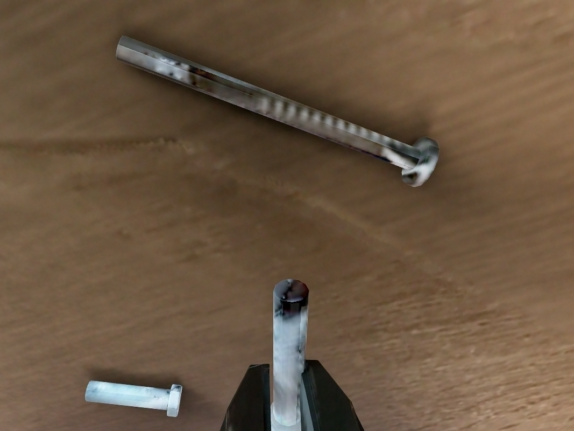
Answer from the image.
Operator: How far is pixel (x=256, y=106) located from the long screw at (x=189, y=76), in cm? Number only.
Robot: 1.7
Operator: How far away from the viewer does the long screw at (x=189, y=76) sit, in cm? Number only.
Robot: 10.5
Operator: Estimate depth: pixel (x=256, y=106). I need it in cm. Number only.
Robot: 10.9
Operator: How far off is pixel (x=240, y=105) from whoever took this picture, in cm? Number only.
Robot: 11.0
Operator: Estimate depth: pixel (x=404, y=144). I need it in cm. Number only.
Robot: 11.7
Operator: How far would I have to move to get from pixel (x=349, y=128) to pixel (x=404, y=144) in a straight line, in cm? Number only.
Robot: 1.5
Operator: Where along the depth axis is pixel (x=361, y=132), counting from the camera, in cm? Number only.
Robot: 11.4
